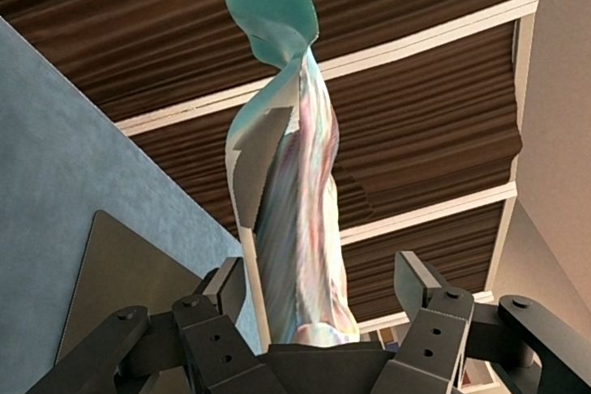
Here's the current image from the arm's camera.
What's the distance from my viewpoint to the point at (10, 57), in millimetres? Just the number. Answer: 269
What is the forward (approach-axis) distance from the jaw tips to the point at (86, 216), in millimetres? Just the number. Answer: 149
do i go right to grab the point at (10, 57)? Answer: No
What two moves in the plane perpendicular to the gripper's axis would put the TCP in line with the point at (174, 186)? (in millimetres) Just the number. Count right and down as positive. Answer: (-210, 21)
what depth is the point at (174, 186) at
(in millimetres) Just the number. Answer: 476
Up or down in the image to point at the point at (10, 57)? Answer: up
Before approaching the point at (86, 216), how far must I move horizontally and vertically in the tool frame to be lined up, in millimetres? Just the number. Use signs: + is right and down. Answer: (-217, 15)
